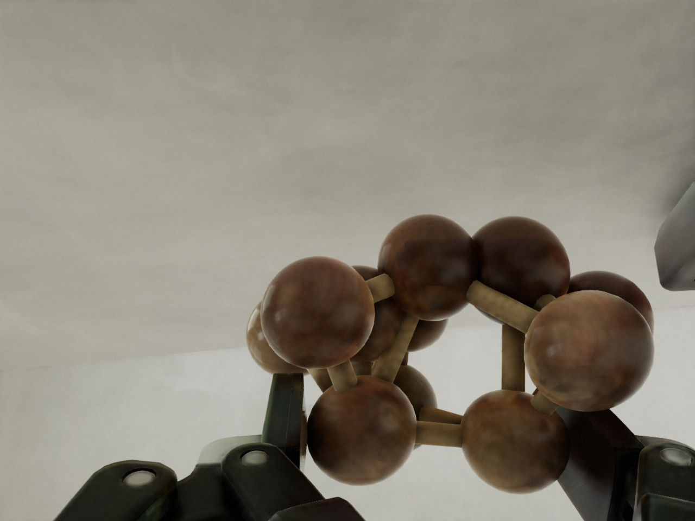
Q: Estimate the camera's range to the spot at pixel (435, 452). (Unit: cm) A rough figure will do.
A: Maybe 32 centimetres.
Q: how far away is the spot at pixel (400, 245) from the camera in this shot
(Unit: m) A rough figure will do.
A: 0.15 metres or so.
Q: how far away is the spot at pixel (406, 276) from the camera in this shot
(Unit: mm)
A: About 147 millimetres from the camera.
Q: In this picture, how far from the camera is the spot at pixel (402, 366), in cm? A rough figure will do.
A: I'd say 18 centimetres.
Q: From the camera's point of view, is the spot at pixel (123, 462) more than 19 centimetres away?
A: no
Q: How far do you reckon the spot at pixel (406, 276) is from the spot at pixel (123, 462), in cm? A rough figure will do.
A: Close to 7 centimetres.
